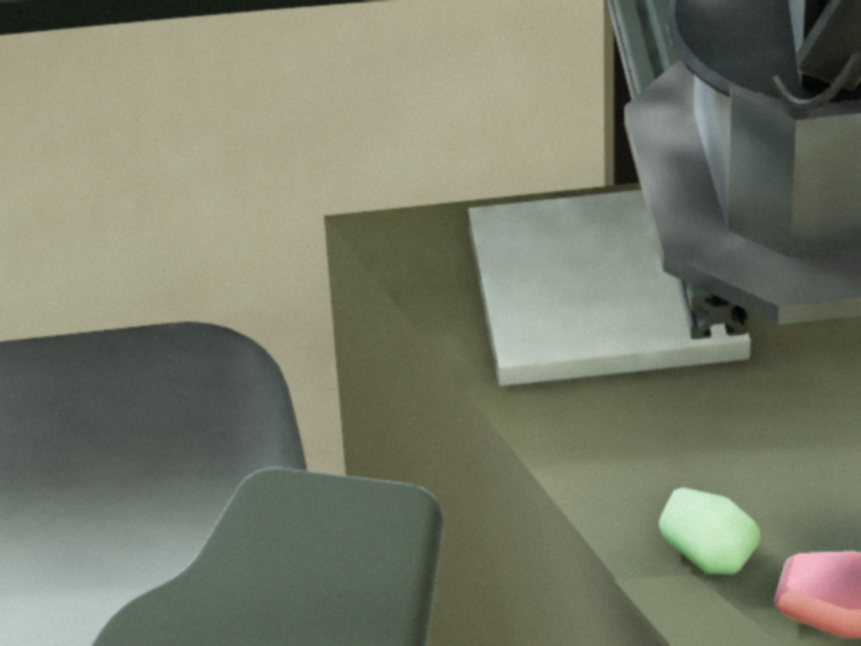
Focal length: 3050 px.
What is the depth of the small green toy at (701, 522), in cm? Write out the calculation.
Real span ≈ 4.2 cm
Opposite edges: (670, 496), (746, 560)
Span in the image = √((746 - 670)² + (560 - 496)²) = 99 px
Distance from the camera = focal length × real span / span in the image = 3050 × 4.2 / 99 = 129.4 cm
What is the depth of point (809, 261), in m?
1.037
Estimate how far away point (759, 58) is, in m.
1.025
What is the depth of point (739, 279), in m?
1.032
